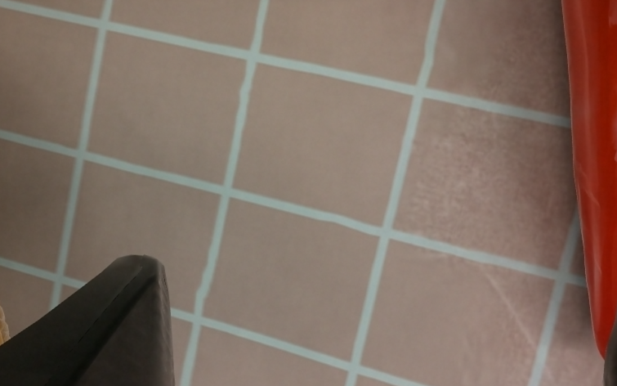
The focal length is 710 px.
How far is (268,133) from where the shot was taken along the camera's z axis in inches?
7.97

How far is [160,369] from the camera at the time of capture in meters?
0.086

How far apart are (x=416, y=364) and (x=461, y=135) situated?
2.49 inches

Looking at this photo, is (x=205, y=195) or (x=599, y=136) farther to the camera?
(x=205, y=195)

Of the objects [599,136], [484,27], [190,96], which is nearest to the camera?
[599,136]

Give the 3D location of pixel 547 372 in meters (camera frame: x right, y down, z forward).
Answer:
(0.063, 0.047, 0.189)

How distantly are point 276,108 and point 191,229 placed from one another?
0.044 meters

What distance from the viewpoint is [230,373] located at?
210mm

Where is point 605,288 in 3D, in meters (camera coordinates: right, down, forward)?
(0.070, 0.022, 0.167)

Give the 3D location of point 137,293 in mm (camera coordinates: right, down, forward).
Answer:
(-19, 11, 78)

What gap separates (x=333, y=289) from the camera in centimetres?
20.0

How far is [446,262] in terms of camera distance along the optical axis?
192mm

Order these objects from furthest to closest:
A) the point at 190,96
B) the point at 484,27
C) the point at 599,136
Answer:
1. the point at 190,96
2. the point at 484,27
3. the point at 599,136

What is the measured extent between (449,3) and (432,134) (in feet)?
0.113

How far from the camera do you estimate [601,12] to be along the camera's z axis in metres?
0.152

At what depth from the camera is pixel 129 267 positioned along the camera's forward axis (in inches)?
3.39

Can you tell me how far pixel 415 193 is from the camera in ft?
0.635

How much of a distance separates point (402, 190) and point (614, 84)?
6.2 cm

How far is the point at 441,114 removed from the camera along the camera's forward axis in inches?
7.53

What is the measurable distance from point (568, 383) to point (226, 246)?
0.330 feet

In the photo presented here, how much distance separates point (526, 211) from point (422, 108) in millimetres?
39

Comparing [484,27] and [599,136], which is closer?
[599,136]

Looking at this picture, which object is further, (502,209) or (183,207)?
(183,207)
